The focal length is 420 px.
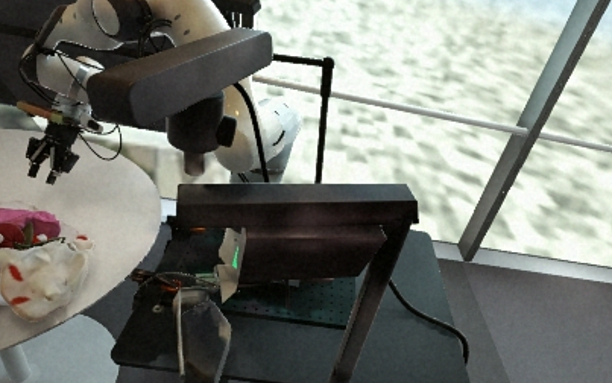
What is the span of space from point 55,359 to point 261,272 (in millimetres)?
1687

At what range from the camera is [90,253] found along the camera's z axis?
3.408ft

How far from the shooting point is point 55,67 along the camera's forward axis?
1083 millimetres

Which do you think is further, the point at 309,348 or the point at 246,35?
the point at 309,348

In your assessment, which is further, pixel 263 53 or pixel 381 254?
pixel 381 254

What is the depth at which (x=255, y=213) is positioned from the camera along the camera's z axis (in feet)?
1.18

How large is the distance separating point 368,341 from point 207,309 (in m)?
0.37

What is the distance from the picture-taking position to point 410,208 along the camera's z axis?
15.35 inches

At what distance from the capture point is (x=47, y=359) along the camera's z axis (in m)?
1.65

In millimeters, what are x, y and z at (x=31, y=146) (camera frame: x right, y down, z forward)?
(-744, -116, 1203)

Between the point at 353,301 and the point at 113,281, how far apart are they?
60.1 centimetres

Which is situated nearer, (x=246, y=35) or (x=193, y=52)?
(x=193, y=52)

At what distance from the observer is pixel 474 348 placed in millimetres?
2026

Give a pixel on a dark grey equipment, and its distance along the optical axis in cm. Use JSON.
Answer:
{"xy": [205, 344], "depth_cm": 77.2}

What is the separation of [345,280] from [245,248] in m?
0.75

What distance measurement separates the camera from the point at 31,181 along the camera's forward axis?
1.35m

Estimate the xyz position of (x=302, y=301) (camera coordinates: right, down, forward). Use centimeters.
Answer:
(-0.5, 26.7, 98.7)

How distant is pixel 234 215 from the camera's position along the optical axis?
1.169 feet
